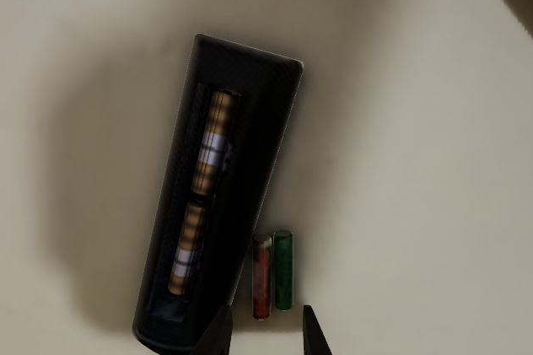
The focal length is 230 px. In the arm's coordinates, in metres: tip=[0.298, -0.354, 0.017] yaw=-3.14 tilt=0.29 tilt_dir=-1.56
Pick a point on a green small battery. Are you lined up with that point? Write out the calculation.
Green small battery: at (285, 270)
Spot straight below the gripper: (270, 286)
Error right in the image: about 0.008 m
Error up in the image: about 0.011 m
Image right, in the arm's axes = (cos(yaw), sin(yaw)) = (cos(-3.14), sin(-3.14)) = (-1.000, -0.002)
Image up, in the arm's axes = (-sin(yaw), cos(yaw)) = (0.002, -1.000)
Move = error right * image right + error up * image up = 0.008 * (-1.000, -0.002) + 0.011 * (0.002, -1.000) = (-0.008, -0.011) m
New position = tip + move = (0.298, -0.354) + (-0.008, -0.011) = (0.290, -0.365) m
Length of the move = sqrt((-0.008)^2 + (-0.011)^2) = 0.014 m
Lined up (within 0.02 m)? 0.014 < 0.02, so yes
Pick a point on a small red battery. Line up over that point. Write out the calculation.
Small red battery: at (261, 267)
Spot straight below the gripper: (270, 286)
Error right in the image: about -0.005 m
Error up in the image: about 0.013 m
Image right, in the arm's axes = (cos(yaw), sin(yaw)) = (cos(-3.14), sin(-3.14)) = (-1.000, -0.002)
Image up, in the arm's axes = (-sin(yaw), cos(yaw)) = (0.002, -1.000)
Move = error right * image right + error up * image up = -0.005 * (-1.000, -0.002) + 0.013 * (0.002, -1.000) = (0.005, -0.013) m
New position = tip + move = (0.298, -0.354) + (0.005, -0.013) = (0.303, -0.367) m
Length of the move = sqrt(0.005^2 + (-0.013)^2) = 0.014 m
Lined up before moving (within 0.02 m)? 0.014 < 0.02, so yes
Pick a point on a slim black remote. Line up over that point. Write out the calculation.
Slim black remote: at (217, 123)
Spot straight below the gripper: (270, 286)
Error right in the image: about -0.022 m
Error up in the image: about 0.085 m
Image right, in the arm's axes = (cos(yaw), sin(yaw)) = (cos(-3.14), sin(-3.14)) = (-1.000, -0.002)
Image up, in the arm's axes = (-sin(yaw), cos(yaw)) = (0.002, -1.000)
Move = error right * image right + error up * image up = -0.022 * (-1.000, -0.002) + 0.085 * (0.002, -1.000) = (0.022, -0.085) m
New position = tip + move = (0.298, -0.354) + (0.022, -0.085) = (0.320, -0.439) m
Length of the move = sqrt(0.022^2 + (-0.085)^2) = 0.088 m
Lined up before moving (within 0.02 m)? 0.088 >= 0.02, so no
